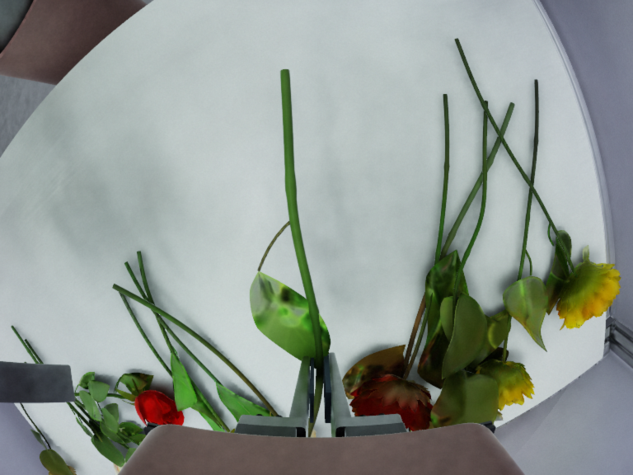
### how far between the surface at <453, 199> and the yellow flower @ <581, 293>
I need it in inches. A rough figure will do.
My estimate is 7 inches.

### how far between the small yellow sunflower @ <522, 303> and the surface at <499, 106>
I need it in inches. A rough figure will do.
My estimate is 7 inches.

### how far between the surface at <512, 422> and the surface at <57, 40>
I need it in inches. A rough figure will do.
My estimate is 30 inches.

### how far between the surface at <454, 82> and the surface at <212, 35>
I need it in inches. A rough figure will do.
My estimate is 8 inches.

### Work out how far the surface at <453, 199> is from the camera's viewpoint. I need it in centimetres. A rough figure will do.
Somewhere near 25 centimetres.

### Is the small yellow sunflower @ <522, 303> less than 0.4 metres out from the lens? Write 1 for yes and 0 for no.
1

